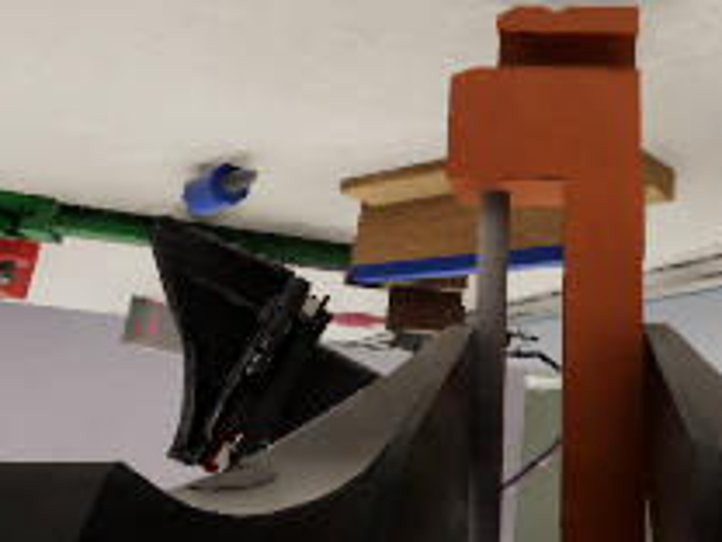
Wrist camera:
I'd like the distance from the camera to the orange rectangular post at pixel (550, 88). about 5 inches
From the point at (102, 251), how far is the point at (348, 387)? about 9 inches
How far is the pin at pixel (216, 189) from where the picture was taken? about 13 inches
